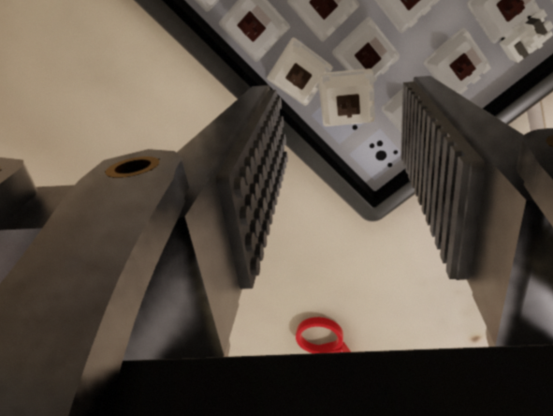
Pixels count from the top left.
What depth does the camera see the red switch puller at pixel column 324, row 349 at?
21.4 cm.

Tell me the distance between the camera and the white switch at pixel column 356, row 106.
9.7 cm.

Between pixel column 479, row 122 and pixel column 402, row 62, which is nearer the lens?
Pixel column 479, row 122.

What's the depth of pixel column 548, row 104 in this frame?
12.4 cm.

The white switch at pixel column 356, row 106 is how far from the red switch puller at pixel column 324, row 349?
15.7 cm.

Which is further into the scene, pixel column 186, row 264 or pixel column 164, row 22?
Pixel column 164, row 22.

Quick check: how far is pixel column 548, row 104 from pixel column 504, row 78?
3.0 cm.

